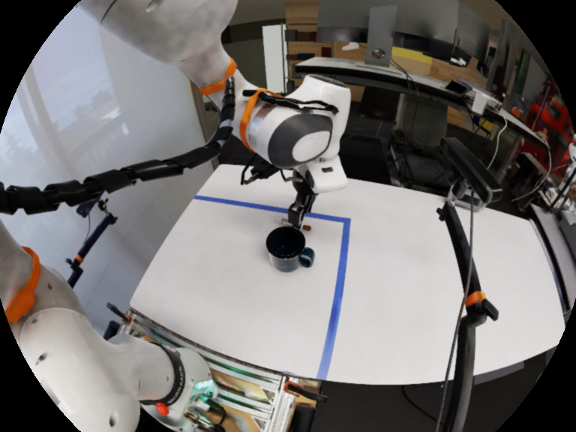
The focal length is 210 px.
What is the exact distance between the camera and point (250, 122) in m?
0.261

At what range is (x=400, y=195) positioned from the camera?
77.9 centimetres

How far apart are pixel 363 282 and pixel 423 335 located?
0.242 metres

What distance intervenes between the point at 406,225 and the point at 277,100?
0.649 meters

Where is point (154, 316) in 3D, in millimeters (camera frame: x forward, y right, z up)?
(470, -392, -295)

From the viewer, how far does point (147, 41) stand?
0.084m

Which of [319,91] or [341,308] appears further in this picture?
[341,308]

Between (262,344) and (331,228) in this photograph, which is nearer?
(262,344)

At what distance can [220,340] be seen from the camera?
1.440 feet

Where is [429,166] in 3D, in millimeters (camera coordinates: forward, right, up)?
(1350, 1131, 393)

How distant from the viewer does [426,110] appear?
122.0 centimetres

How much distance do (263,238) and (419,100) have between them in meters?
1.571

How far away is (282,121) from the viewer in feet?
0.770

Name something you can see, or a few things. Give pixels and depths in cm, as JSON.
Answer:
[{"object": "dark mug", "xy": [280, 248], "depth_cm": 61.3}]

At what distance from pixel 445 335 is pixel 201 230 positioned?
859mm

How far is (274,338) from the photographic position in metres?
0.446

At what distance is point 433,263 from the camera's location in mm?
554

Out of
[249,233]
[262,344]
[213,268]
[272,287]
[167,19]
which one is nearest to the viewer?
[167,19]
